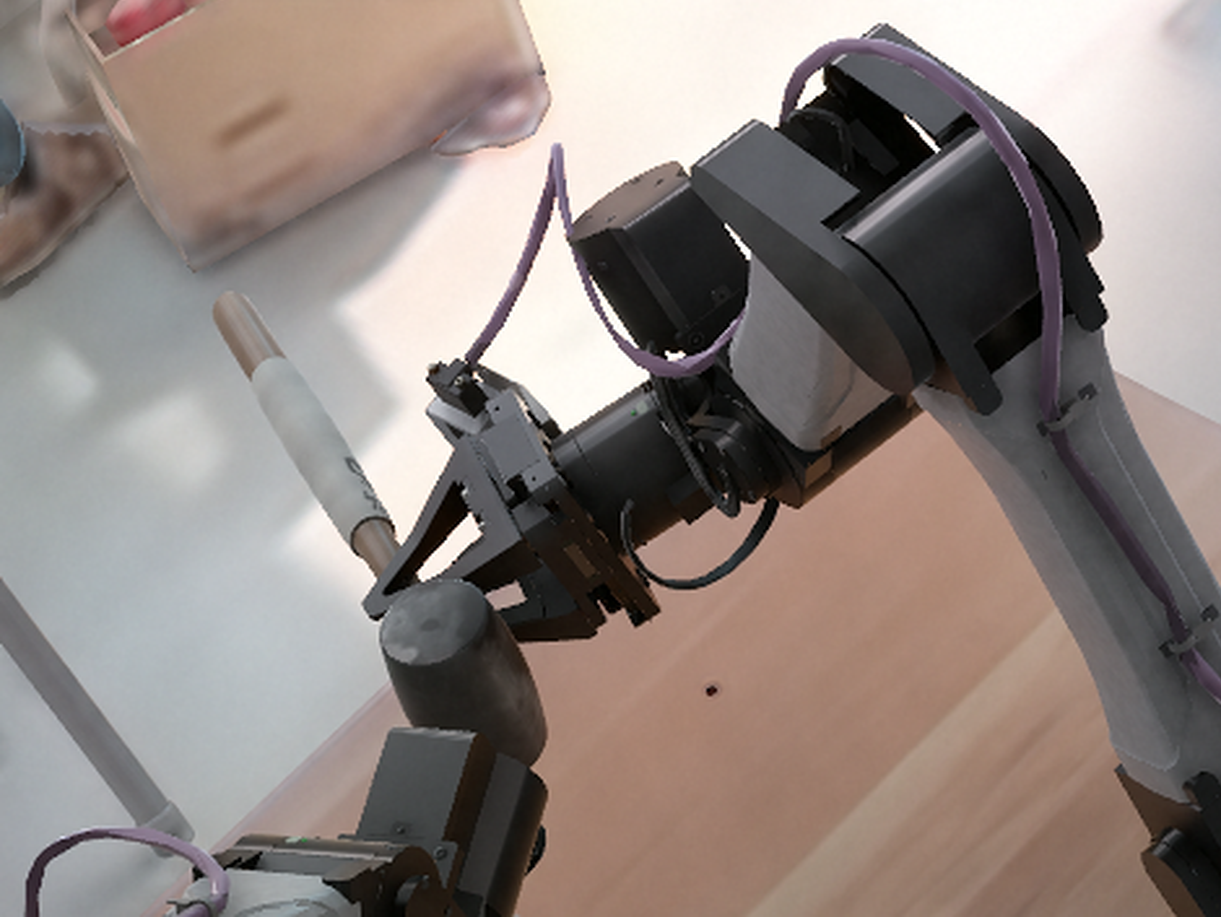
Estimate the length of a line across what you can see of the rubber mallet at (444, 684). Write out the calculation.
Actual size ≈ 5.3 cm
Endpoints: (401, 706), (519, 647)
Size in the image = √((519 − 401)² + (706 − 647)²) = 132 px
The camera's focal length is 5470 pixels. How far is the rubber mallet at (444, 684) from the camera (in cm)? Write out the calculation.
Depth = focal length × actual size / size in the image = 5470 × 5.3 / 132 = 219.6 cm
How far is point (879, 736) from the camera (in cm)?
233.9
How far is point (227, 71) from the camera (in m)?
3.71
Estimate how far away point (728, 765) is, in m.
2.35
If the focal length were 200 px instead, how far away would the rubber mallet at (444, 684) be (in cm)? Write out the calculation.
Depth = focal length × actual size / size in the image = 200 × 5.3 / 132 = 8.0 cm
